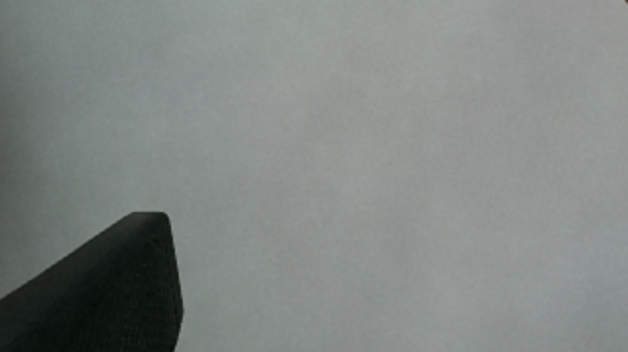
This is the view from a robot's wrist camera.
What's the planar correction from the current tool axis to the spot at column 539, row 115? right: 4.2cm, down: 8.2cm
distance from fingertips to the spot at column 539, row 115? 25.0cm
